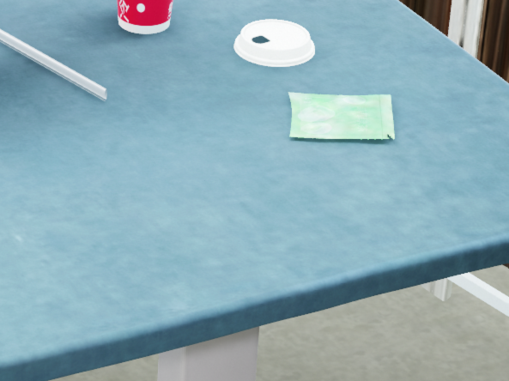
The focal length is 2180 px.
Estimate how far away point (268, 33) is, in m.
2.145
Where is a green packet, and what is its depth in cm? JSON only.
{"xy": [339, 123], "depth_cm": 199.8}
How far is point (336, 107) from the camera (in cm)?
202.8
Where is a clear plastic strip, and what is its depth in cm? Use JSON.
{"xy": [79, 78], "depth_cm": 205.2}
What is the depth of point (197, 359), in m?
1.975
